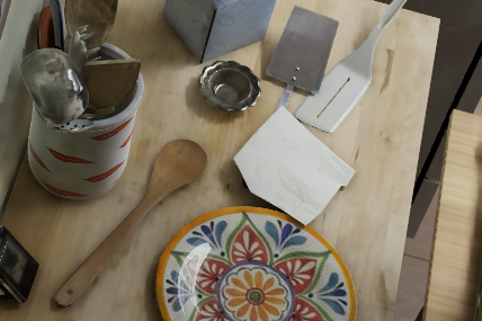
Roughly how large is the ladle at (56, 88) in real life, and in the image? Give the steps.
Real size ≈ 9.3 cm
Endpoints: (37, 49), (72, 120)
Size in pixels = √((72 − 37)² + (120 − 49)²) = 79 px
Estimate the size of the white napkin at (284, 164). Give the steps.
Real size ≈ 14.3 cm
Endpoints: (252, 135), (327, 203)
Size in pixels = √((327 − 252)² + (203 − 135)²) = 101 px
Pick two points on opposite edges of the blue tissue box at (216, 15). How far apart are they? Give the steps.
Real size ≈ 16.4 cm
Endpoints: (163, 15), (271, 15)
Size in pixels = 271 − 163 = 108 px
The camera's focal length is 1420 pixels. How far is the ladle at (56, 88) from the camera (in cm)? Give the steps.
Depth = focal length × real size ÷ size in pixels = 1420 × 9.3 ÷ 79 = 167.2 cm
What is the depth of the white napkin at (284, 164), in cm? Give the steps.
Depth = focal length × real size ÷ size in pixels = 1420 × 14.3 ÷ 101 = 201.0 cm
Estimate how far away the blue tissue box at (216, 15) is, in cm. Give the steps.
Depth = focal length × real size ÷ size in pixels = 1420 × 16.4 ÷ 108 = 215.6 cm
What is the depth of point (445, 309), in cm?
197.5
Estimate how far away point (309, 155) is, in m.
2.01
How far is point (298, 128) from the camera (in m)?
2.03
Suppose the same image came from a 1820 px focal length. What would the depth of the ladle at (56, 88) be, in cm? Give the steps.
Depth = focal length × real size ÷ size in pixels = 1820 × 9.3 ÷ 79 = 214.3 cm
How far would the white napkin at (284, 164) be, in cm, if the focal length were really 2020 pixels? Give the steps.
Depth = focal length × real size ÷ size in pixels = 2020 × 14.3 ÷ 101 = 286.0 cm
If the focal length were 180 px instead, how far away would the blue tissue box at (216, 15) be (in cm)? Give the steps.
Depth = focal length × real size ÷ size in pixels = 180 × 16.4 ÷ 108 = 27.3 cm
